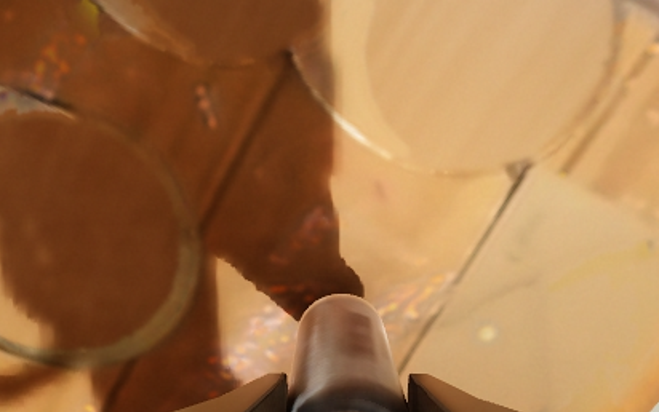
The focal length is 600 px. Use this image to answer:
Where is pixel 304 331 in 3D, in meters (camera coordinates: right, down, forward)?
(-0.007, 0.035, 0.165)

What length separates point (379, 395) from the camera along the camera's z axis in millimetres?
126

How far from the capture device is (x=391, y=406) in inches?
4.93

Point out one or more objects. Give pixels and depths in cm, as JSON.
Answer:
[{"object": "small bottle", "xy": [339, 348], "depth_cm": 14.3}]

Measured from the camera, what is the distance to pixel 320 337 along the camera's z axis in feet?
0.500

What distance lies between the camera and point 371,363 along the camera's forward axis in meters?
0.138

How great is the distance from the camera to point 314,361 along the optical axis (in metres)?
0.141

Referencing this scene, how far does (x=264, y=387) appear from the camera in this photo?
11.9cm

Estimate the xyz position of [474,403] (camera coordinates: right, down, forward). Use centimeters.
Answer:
(2.5, 3.4, 10.2)

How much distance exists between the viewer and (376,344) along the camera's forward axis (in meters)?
0.151

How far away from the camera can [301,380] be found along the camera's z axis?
0.448 feet
